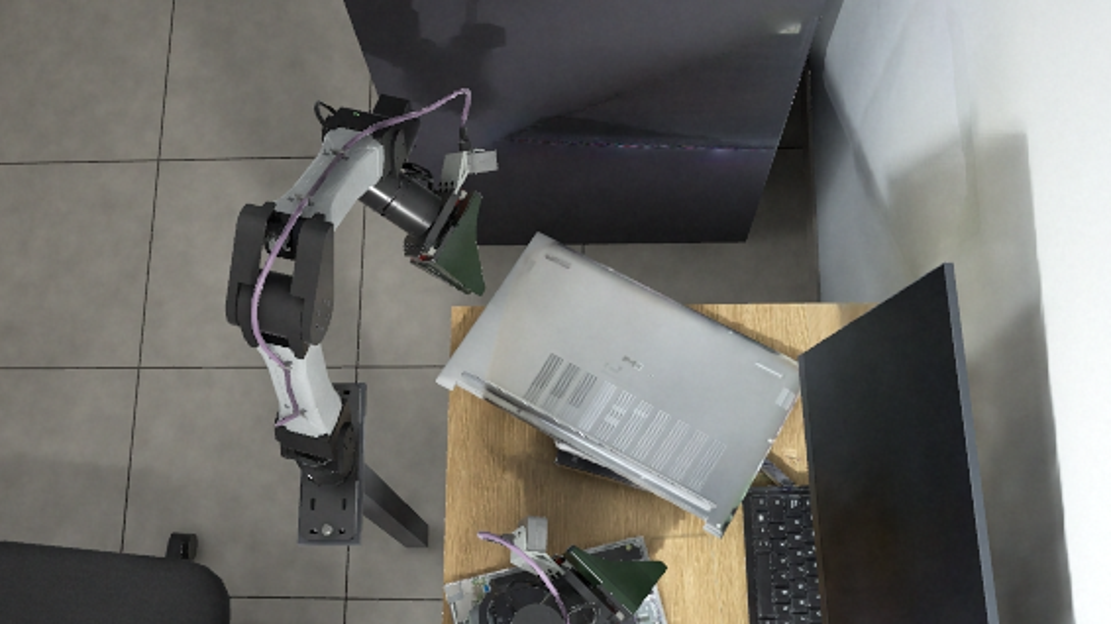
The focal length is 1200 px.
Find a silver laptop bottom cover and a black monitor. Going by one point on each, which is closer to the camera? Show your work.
Silver laptop bottom cover: at (725, 415), depth ≈ 146.3 cm
Black monitor: at (939, 621), depth ≈ 109.1 cm
Depths: 109.1 < 146.3
Closer to the camera: black monitor
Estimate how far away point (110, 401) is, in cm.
238.1
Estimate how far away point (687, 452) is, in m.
1.444
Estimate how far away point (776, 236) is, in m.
2.338
